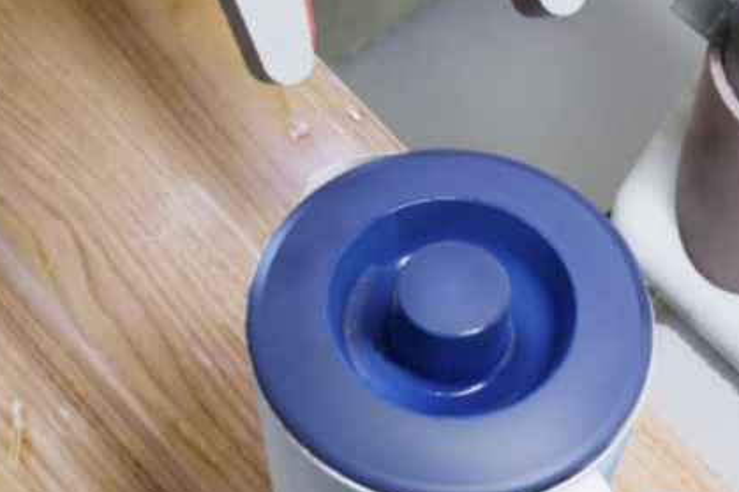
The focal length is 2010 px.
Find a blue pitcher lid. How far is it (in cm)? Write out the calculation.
Position in the image: (503, 297)
Endpoints: (270, 238), (627, 416)
Size in the image = sqrt((627 - 270)^2 + (416 - 238)^2) = 399 px
True size: about 15.8 cm
Distance from the camera = focal length * true size / size in the image = 2010 * 15.8 / 399 = 79.6 cm
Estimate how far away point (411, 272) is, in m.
0.770
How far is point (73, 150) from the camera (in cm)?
113.6
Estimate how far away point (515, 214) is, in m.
0.801
